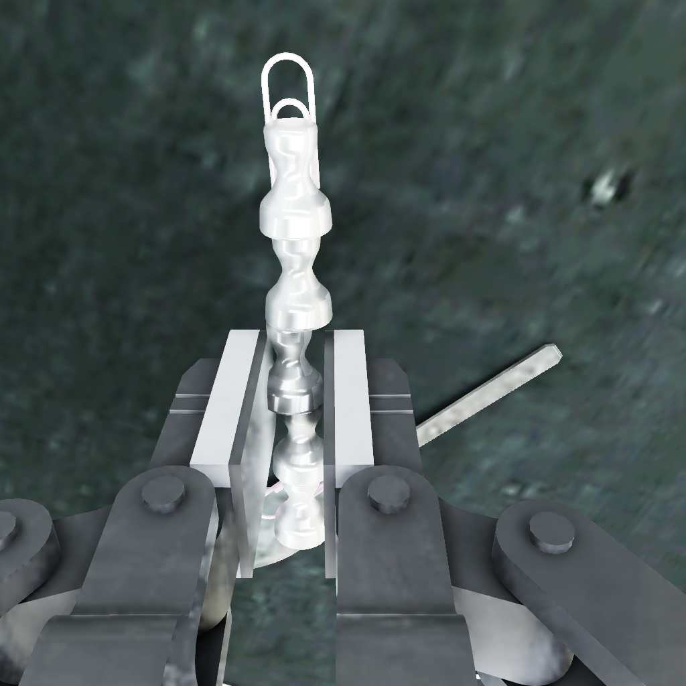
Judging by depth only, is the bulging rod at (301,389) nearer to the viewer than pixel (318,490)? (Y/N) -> Y
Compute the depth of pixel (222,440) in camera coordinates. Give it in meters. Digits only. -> 0.095
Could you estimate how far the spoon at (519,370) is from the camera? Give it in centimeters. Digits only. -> 18.3
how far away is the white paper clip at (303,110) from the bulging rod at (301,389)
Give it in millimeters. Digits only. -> 44
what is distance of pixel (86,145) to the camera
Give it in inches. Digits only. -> 6.2
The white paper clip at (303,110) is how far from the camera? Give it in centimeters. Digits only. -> 10.5
